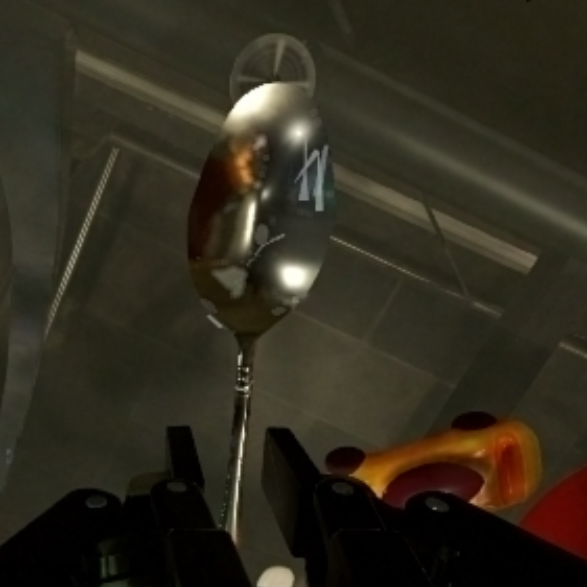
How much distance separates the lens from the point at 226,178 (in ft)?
0.536

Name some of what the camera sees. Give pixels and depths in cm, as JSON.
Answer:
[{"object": "metal spoon", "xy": [253, 255], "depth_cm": 18.0}]

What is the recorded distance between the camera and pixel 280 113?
156 mm

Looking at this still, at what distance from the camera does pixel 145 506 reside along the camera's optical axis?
11.7cm

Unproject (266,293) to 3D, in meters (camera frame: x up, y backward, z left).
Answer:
(0.000, -0.181, 0.012)

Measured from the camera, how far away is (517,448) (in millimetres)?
198

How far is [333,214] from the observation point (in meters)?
0.171

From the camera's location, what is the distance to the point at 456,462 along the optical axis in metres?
0.195

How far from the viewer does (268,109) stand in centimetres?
15.5

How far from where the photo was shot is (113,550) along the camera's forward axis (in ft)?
0.335
